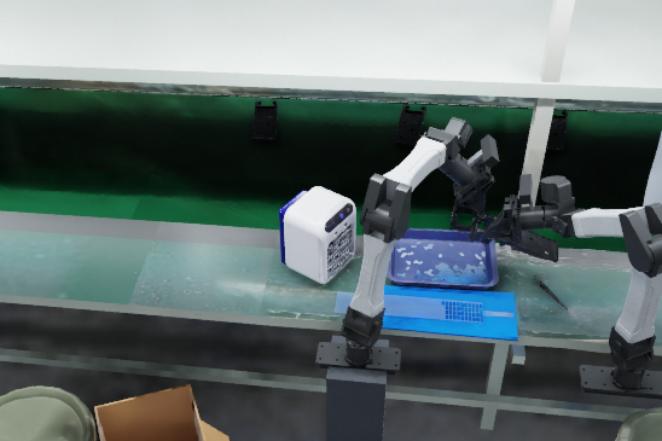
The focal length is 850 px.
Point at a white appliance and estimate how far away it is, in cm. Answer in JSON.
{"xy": [324, 216], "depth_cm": 212.7}
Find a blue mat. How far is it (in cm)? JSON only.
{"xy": [474, 321], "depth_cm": 210.7}
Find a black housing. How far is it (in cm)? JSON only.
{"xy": [259, 119], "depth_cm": 290.1}
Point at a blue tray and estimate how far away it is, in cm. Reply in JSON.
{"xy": [451, 250], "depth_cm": 231.8}
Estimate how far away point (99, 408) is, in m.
2.394
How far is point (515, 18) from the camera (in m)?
2.243
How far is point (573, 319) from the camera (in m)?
2.104
